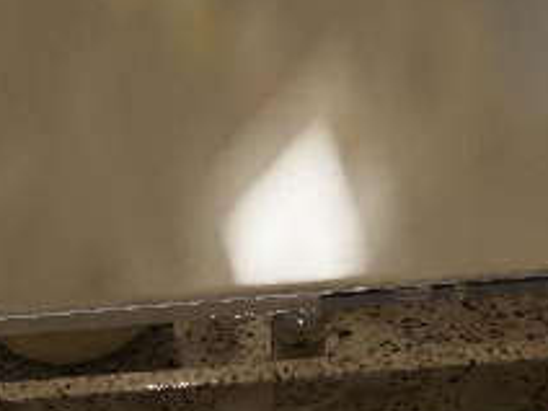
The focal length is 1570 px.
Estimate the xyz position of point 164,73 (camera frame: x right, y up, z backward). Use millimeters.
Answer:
(-72, 86, -1023)

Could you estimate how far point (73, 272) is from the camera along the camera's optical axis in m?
1.163

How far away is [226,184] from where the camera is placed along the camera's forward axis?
110.9 centimetres

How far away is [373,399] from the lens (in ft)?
4.457

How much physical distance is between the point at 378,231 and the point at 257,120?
15.3cm

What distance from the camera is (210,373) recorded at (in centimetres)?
129.3

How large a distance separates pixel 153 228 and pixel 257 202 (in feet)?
0.255

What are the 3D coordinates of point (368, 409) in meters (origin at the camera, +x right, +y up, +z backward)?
(0.081, -0.177, -1.370)

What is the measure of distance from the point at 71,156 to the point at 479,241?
318 millimetres

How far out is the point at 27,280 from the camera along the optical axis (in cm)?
116.4

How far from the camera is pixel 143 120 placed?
1052mm

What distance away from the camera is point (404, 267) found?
1198 mm

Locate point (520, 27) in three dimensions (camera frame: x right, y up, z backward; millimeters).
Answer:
(158, 115, -1026)

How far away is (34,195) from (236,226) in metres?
0.150

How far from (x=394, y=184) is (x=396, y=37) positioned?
5.57 inches

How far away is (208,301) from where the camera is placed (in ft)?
3.952

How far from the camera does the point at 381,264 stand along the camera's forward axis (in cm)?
119.3
